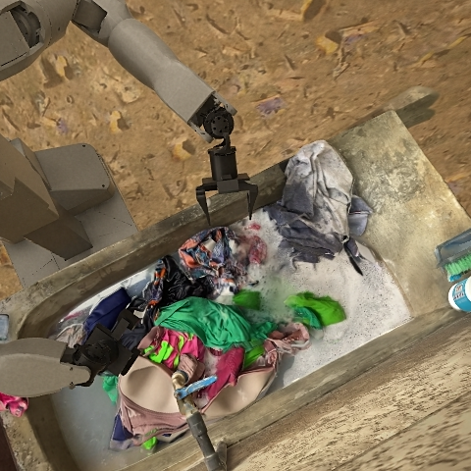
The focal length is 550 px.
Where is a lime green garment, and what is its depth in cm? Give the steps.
Position in the image: (333, 322)
Endpoints: (302, 297), (343, 336)
Span in the image = sqrt((343 - 302)^2 + (336 - 297)^2) = 57 px
Physical span ≈ 13.8 cm
Depth = focal length * physical span / span in the image = 550 * 13.8 / 57 = 133.2 cm
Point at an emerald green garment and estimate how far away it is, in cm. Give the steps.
Position in the image: (223, 330)
Endpoints: (166, 306), (258, 344)
Span in the image = sqrt((258 - 166)^2 + (344 - 306)^2) = 100 px
Physical span ≈ 24.4 cm
Depth = focal length * physical span / span in the image = 550 * 24.4 / 100 = 134.2 cm
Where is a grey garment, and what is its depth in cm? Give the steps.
Position in the image: (334, 180)
Endpoints: (288, 163), (358, 254)
Span in the image = sqrt((358 - 288)^2 + (254 - 163)^2) = 115 px
Physical span ≈ 29.3 cm
Depth = focal length * physical span / span in the image = 550 * 29.3 / 115 = 140.1 cm
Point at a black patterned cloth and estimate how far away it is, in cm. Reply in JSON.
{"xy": [173, 280], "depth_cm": 139.6}
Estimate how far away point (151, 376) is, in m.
1.30
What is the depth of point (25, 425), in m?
1.27
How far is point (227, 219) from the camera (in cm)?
141.4
